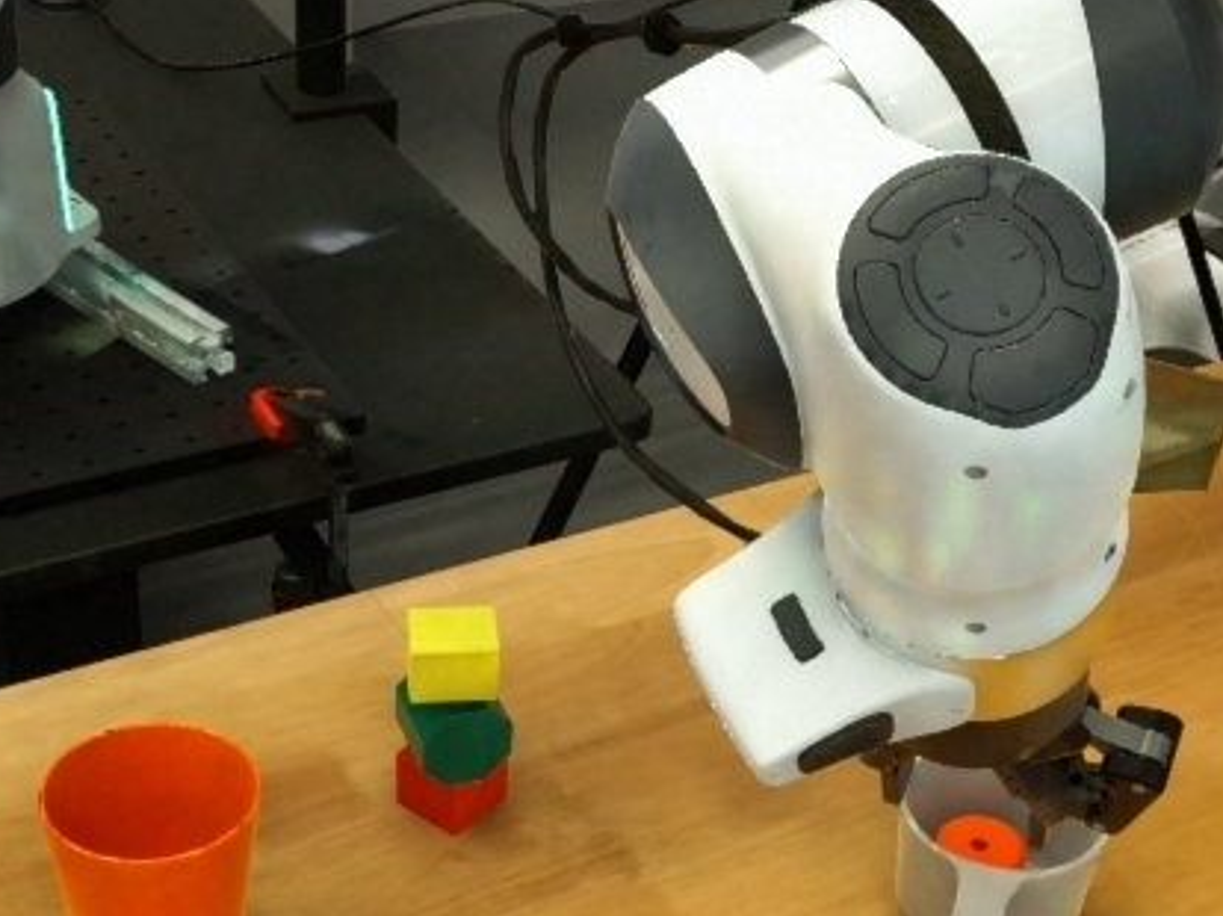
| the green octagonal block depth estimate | 98.2 centimeters |
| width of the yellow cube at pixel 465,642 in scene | 3.5 centimeters |
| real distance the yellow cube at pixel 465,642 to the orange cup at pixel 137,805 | 13.6 centimeters |
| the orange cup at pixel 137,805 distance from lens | 93.2 centimeters |
